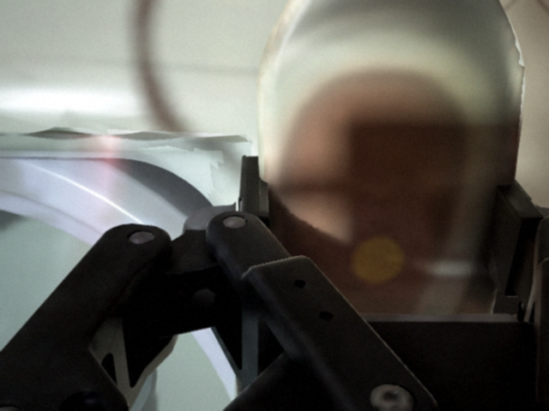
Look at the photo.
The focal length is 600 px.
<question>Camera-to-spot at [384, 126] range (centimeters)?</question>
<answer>approx. 14.2 centimeters</answer>
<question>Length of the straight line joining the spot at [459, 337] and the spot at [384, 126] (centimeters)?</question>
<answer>approx. 6.1 centimeters</answer>
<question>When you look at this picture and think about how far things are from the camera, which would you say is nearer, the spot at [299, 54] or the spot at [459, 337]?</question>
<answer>the spot at [459, 337]</answer>
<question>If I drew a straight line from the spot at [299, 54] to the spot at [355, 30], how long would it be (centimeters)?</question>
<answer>approx. 1.4 centimeters</answer>
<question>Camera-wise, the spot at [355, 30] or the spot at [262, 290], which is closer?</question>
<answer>the spot at [262, 290]</answer>
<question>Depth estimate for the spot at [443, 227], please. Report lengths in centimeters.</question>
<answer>approx. 15.1 centimeters</answer>
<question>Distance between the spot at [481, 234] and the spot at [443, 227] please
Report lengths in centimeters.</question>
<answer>approx. 1.0 centimeters</answer>
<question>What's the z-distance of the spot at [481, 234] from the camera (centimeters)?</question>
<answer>approx. 15.2 centimeters</answer>
